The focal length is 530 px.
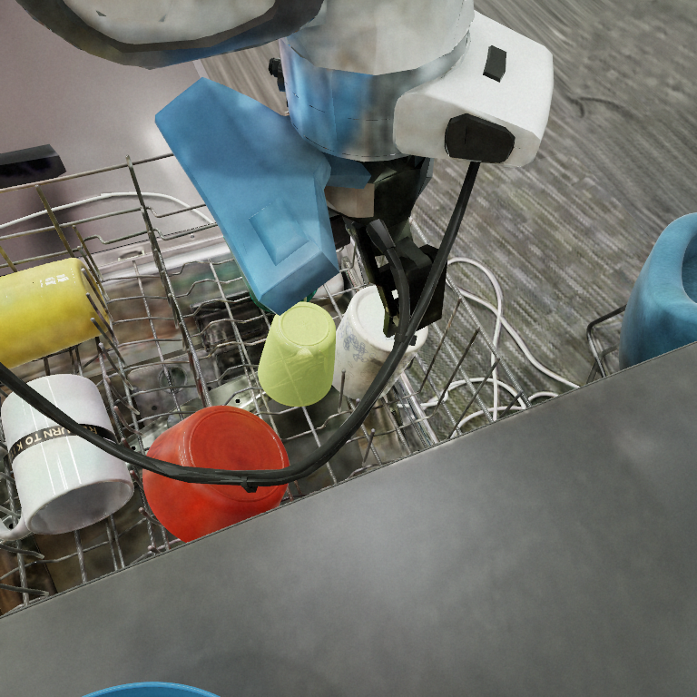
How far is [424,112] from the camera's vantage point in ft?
0.755

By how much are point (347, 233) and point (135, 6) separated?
27.0 cm

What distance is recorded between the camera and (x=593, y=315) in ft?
4.650

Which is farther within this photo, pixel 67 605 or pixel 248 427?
pixel 248 427

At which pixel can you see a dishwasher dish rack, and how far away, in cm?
(238, 397), 59.1 cm

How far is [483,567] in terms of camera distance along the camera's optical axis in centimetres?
24.3

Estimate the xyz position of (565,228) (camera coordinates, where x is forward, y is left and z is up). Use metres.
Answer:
(1.577, -0.645, 0.357)

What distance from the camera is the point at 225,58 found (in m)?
1.880

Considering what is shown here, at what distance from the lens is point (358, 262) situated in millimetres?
781

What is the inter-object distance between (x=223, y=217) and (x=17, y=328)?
0.351m

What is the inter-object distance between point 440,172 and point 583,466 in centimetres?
153.0

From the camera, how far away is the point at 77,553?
482 millimetres

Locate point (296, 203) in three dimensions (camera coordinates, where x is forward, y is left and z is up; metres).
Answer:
(0.239, 0.023, 0.065)

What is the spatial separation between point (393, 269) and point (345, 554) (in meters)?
0.132

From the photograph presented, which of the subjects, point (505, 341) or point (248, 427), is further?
point (505, 341)

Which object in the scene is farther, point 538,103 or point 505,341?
point 505,341

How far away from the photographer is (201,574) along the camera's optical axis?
23.2 cm

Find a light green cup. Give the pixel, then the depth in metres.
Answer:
(308, 366), 0.475 metres

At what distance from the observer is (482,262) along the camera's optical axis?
1480 mm
